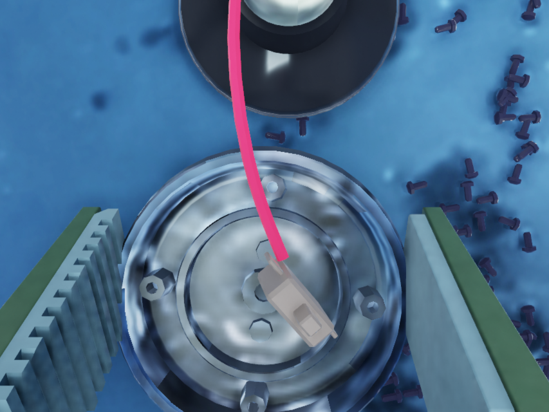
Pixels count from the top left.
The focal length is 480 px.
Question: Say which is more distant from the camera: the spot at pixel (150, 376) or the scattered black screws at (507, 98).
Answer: the scattered black screws at (507, 98)

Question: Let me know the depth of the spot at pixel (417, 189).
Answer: ~14.1 cm

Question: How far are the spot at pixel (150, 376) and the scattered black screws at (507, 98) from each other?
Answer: ~12.0 cm

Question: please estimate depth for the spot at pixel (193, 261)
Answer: ~10.6 cm

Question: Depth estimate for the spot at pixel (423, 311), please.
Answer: ~8.4 cm

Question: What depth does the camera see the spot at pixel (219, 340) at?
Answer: ~10.9 cm

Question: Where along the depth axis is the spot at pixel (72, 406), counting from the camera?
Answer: ~7.7 cm

